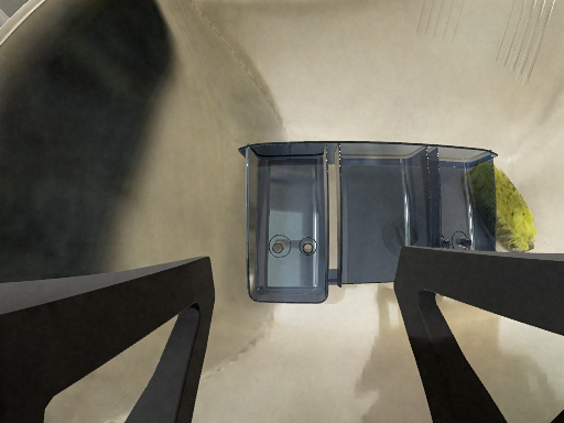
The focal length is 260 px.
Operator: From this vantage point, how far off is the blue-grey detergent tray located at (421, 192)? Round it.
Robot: 22 cm
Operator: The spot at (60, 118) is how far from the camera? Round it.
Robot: 10 cm
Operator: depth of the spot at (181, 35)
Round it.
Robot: 20 cm
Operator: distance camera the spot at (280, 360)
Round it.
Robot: 18 cm
